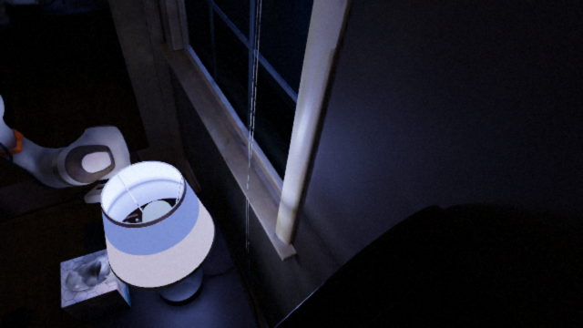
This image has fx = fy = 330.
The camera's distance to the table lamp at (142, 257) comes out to 585 millimeters.
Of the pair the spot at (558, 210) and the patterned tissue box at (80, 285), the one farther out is the patterned tissue box at (80, 285).
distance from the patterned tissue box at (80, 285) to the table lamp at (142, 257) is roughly 281 millimeters
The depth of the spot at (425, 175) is 360 millimeters.
